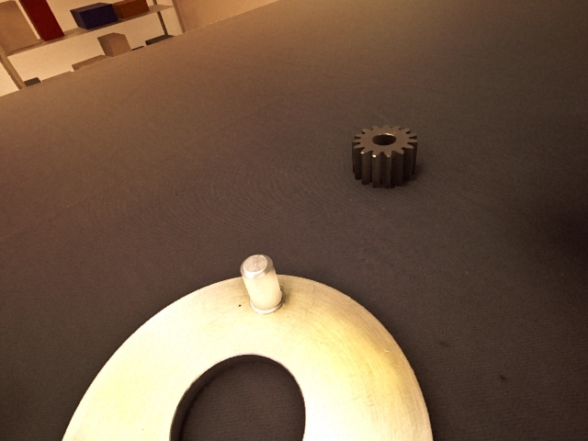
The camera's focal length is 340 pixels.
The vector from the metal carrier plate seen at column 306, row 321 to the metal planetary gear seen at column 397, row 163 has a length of 12.0 cm.
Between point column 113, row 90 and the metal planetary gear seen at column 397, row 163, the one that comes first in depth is the metal planetary gear seen at column 397, row 163.
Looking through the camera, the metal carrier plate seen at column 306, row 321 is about 15.4 cm away.
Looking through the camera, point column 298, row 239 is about 20.5 cm away.
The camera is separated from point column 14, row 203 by 28.8 cm.
